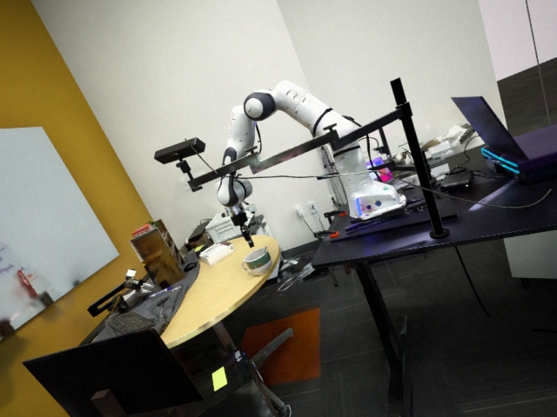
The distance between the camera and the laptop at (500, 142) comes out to 4 feet.
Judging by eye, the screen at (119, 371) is 3 feet from the camera.
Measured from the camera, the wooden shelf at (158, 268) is 6 feet away.
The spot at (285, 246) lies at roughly 11 feet from the camera.
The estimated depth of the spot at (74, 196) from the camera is 8 feet.
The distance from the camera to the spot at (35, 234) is 7 feet.
